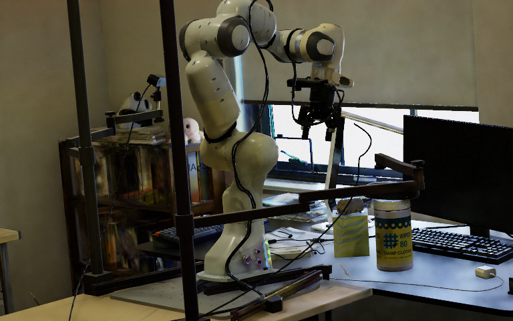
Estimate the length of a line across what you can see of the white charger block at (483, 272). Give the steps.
Actual size ≈ 5.9 cm
Edge pixels: (475, 272), (496, 272)
Size in pixels = 496 − 475 = 21 px
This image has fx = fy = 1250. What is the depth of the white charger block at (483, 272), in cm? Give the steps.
Depth = focal length × actual size ÷ size in pixels = 1250 × 5.9 ÷ 21 = 351.2 cm
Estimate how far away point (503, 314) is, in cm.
315.4
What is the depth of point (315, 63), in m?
3.702
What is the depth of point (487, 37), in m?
4.159
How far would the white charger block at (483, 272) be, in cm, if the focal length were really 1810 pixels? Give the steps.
Depth = focal length × actual size ÷ size in pixels = 1810 × 5.9 ÷ 21 = 508.5 cm
